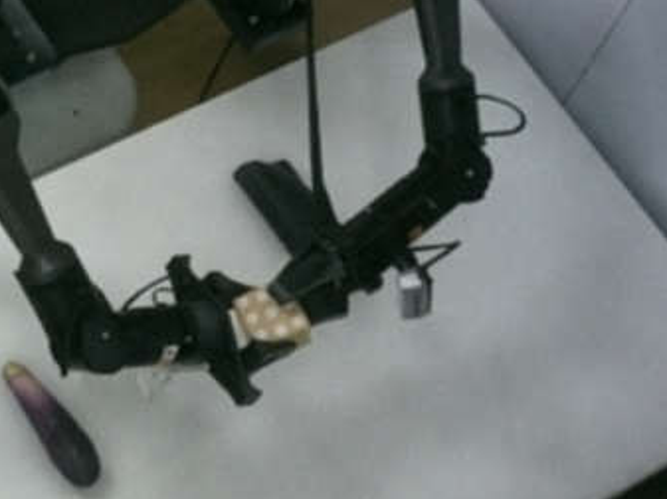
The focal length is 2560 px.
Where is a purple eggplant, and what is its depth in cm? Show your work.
Location: (86, 472)
Edge pixels: (5, 362), (95, 483)
Size in the image = √((95 − 5)² + (483 − 362)²) = 151 px
Physical size ≈ 16.0 cm
Depth = focal length × physical size ÷ size in the image = 2560 × 16.0 ÷ 151 = 271.3 cm
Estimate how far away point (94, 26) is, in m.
2.923
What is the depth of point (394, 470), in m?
2.702
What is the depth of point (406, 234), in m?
2.514
